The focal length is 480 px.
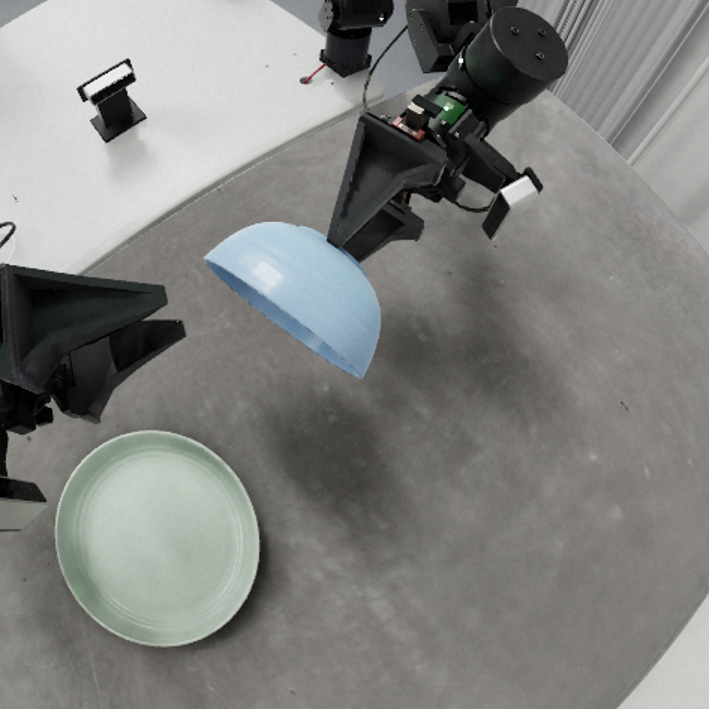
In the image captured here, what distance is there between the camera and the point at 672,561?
42.9 cm

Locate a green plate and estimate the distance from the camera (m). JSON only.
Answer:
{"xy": [197, 555], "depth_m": 0.394}

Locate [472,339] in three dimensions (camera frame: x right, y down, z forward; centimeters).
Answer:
(12.4, -1.6, 49.1)

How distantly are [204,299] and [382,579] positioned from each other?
0.331 m

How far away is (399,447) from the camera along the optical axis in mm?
449

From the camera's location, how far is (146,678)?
0.352 m

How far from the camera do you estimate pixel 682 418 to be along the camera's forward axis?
19.12 inches

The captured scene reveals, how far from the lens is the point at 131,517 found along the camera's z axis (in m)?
0.398

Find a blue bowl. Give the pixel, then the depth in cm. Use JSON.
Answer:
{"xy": [303, 257], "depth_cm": 26.7}

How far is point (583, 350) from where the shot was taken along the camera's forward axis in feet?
1.642

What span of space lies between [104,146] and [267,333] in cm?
35.6

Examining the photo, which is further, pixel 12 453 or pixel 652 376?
pixel 652 376

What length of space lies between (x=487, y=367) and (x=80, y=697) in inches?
21.51

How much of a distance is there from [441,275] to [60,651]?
56.8cm

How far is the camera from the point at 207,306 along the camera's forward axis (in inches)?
18.81

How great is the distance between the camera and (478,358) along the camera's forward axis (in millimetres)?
485

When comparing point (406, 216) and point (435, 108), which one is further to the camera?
point (406, 216)

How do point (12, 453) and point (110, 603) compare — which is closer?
point (110, 603)

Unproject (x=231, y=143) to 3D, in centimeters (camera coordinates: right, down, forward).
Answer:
(-15.1, -26.5, 54.4)
